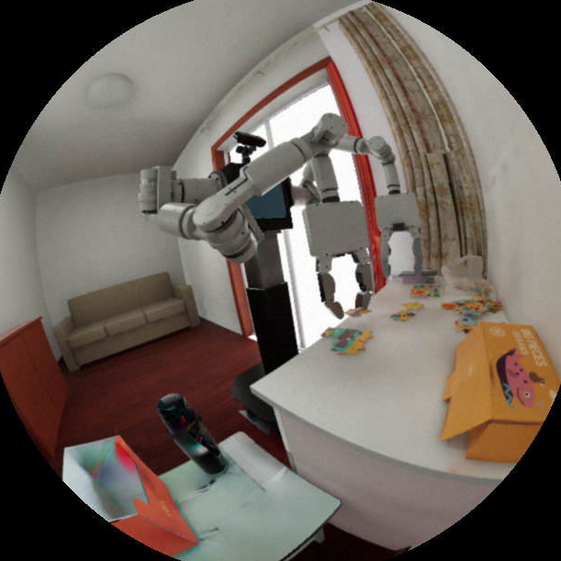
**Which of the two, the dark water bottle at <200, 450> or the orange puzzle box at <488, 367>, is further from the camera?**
The dark water bottle

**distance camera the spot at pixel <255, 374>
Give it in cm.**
Approximately 107.8 centimeters

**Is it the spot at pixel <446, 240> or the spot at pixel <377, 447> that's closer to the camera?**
The spot at pixel <377, 447>

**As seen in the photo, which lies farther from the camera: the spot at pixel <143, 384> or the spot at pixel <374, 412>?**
The spot at pixel <143, 384>

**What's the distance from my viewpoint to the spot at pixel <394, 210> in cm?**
Approximately 59.7 centimeters

